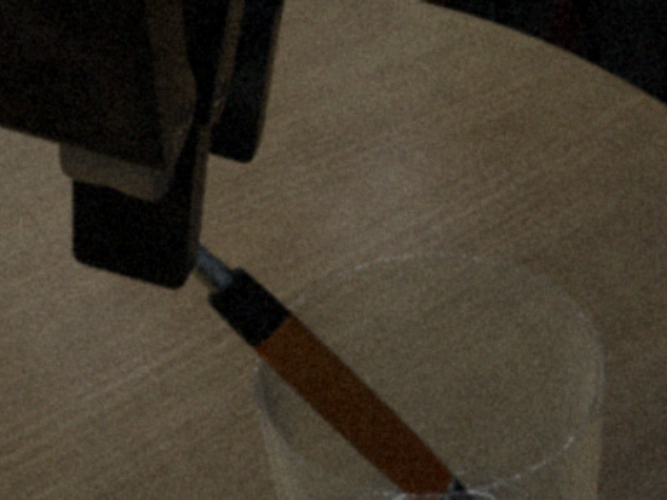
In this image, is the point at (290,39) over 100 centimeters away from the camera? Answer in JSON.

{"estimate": false}

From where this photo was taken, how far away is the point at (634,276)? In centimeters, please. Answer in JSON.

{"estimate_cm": 37}

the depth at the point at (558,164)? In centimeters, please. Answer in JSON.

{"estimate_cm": 44}

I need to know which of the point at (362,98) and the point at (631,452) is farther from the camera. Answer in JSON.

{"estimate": "point at (362,98)"}

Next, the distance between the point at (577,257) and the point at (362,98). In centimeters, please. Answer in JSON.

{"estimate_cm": 18}

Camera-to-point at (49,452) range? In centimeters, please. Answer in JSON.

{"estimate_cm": 33}

